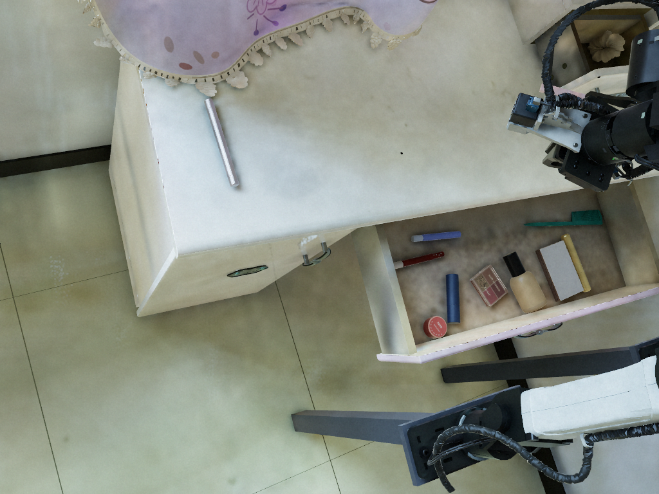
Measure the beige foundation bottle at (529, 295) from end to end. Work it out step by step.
Real size ≈ 6.8 cm
Edge pixels: (519, 275), (536, 309)
Size in pixels = √((536 − 519)² + (309 − 275)²) = 38 px
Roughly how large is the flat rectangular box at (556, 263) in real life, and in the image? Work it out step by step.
Real size ≈ 10.4 cm
Edge pixels: (549, 245), (570, 296)
Size in pixels = √((570 − 549)² + (296 − 245)²) = 55 px
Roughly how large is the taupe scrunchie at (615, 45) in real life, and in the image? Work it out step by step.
Real size ≈ 6.4 cm
Edge pixels: (591, 54), (623, 38)
Size in pixels = √((623 − 591)² + (54 − 38)²) = 36 px
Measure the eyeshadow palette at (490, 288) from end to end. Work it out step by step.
Real size ≈ 6.2 cm
Edge pixels: (479, 271), (498, 300)
Size in pixels = √((498 − 479)² + (300 − 271)²) = 35 px
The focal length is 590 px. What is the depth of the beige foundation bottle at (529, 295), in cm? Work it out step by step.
Depth = focal length × real size / size in pixels = 590 × 6.8 / 38 = 105.6 cm
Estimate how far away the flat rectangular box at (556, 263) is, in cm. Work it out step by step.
Depth = focal length × real size / size in pixels = 590 × 10.4 / 55 = 111.6 cm
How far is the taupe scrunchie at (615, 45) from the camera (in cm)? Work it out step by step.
Depth = focal length × real size / size in pixels = 590 × 6.4 / 36 = 104.9 cm
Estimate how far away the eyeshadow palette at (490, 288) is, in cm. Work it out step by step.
Depth = focal length × real size / size in pixels = 590 × 6.2 / 35 = 104.5 cm
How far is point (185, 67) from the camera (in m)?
0.791
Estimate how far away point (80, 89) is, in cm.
110.6
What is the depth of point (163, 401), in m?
1.392
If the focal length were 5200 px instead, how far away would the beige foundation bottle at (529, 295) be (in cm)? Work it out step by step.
Depth = focal length × real size / size in pixels = 5200 × 6.8 / 38 = 930.5 cm
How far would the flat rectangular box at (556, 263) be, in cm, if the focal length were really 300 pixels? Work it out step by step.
Depth = focal length × real size / size in pixels = 300 × 10.4 / 55 = 56.7 cm
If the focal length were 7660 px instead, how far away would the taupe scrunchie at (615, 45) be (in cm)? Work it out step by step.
Depth = focal length × real size / size in pixels = 7660 × 6.4 / 36 = 1361.8 cm
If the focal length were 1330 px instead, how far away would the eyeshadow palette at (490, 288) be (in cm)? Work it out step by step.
Depth = focal length × real size / size in pixels = 1330 × 6.2 / 35 = 235.6 cm
